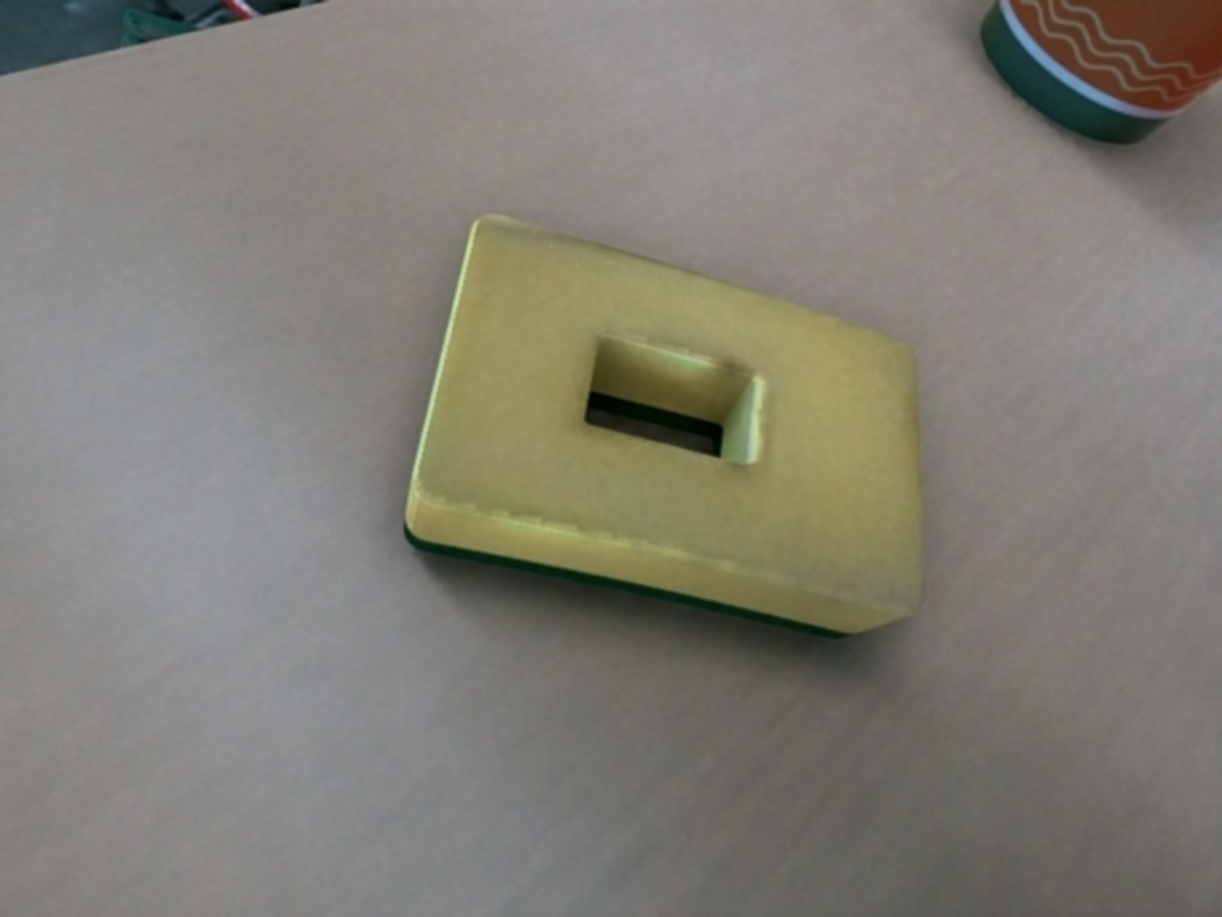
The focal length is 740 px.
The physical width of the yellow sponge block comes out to 6.9cm.
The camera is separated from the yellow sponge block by 13.6cm.
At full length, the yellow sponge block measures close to 9.7cm.
